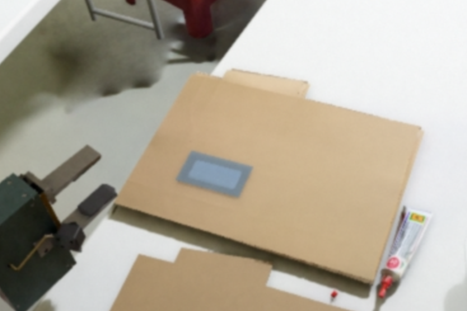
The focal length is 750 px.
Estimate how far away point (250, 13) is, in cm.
240.7
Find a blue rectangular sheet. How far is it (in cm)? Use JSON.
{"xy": [208, 177], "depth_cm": 102.9}
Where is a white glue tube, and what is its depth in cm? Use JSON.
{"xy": [406, 245], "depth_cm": 93.8}
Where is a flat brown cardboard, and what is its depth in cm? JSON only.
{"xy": [325, 207], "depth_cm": 98.5}
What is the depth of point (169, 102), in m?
2.168
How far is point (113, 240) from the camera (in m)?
0.991
